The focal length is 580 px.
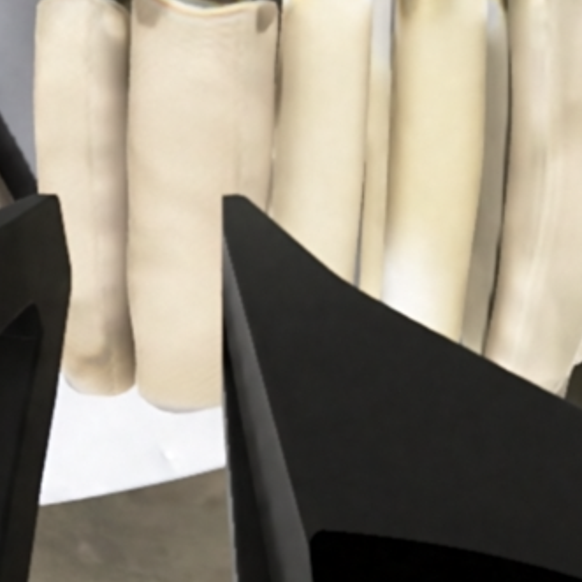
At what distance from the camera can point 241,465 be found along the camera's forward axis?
0.057 m

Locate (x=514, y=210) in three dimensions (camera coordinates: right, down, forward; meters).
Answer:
(0.049, -0.015, 0.118)

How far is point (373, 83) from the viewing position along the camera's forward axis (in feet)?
0.450

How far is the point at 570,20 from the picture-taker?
9.1 cm

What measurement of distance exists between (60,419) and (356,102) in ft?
0.482

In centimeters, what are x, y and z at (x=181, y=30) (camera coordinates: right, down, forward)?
(-1.9, -4.6, 9.3)

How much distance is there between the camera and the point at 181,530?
1.124 m

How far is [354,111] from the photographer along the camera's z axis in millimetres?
115

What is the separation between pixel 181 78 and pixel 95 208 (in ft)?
0.117

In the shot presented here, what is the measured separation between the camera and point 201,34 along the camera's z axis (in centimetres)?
9.3

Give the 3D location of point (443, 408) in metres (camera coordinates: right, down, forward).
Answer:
(0.006, 0.005, 0.023)

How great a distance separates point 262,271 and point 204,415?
16.3 cm

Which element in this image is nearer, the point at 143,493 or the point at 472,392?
the point at 472,392

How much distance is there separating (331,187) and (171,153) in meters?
0.035

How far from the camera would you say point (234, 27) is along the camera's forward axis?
9.4 centimetres

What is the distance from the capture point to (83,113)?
0.343ft

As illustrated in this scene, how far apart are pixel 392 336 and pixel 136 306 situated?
102 mm

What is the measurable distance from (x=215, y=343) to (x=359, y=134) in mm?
55

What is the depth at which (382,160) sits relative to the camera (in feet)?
0.466

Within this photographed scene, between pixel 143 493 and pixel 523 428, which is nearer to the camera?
pixel 523 428
